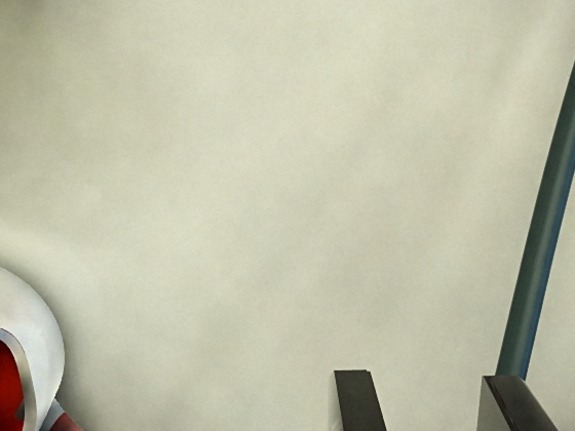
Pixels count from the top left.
What's the depth to the spot at pixel (299, 191)?
Around 0.348 meters.

what is distance of the spot at pixel (489, 182) to the camera
Maybe 0.344 meters.

What's the distance from my viewpoint to the spot at pixel (166, 397)?
About 0.378 meters from the camera.

What is the distance between the camera and the spot at pixel (160, 30)?
Looks like 0.333 meters.

